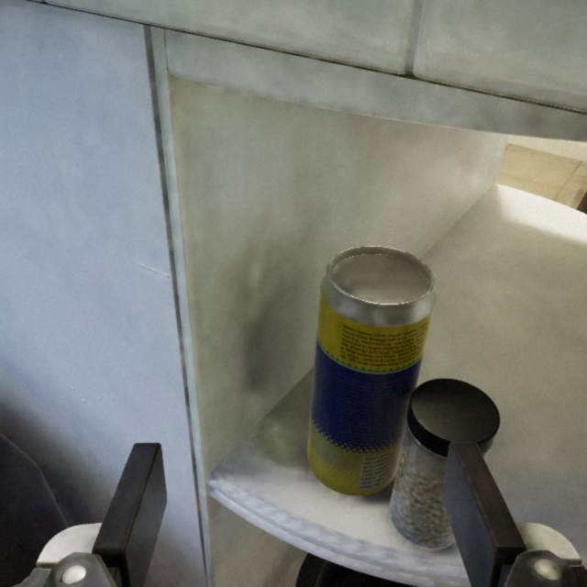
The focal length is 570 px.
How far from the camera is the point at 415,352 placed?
276mm

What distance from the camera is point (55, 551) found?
122 mm

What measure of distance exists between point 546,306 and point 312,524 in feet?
1.00

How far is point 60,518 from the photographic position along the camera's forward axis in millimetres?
408

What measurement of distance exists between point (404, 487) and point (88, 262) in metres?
0.21

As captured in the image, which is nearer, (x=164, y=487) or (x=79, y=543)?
(x=79, y=543)

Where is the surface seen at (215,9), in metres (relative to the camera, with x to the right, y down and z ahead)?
(-0.024, -0.087, 0.174)

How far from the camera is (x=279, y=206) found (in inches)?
12.12

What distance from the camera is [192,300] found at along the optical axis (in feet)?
0.89

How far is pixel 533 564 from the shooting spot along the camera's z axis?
0.369 ft

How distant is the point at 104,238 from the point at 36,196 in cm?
5.4

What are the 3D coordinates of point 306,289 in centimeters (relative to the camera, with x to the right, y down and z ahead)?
(0.9, -0.3, 37.4)

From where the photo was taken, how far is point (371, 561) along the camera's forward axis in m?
0.32

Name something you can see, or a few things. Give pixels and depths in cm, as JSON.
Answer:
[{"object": "tall cylindrical container", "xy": [382, 359], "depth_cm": 27.0}]

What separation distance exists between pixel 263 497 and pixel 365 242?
19.8 cm

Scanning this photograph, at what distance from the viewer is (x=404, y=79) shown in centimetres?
17.1

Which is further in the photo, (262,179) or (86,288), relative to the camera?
(86,288)

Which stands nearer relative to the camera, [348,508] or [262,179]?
[262,179]
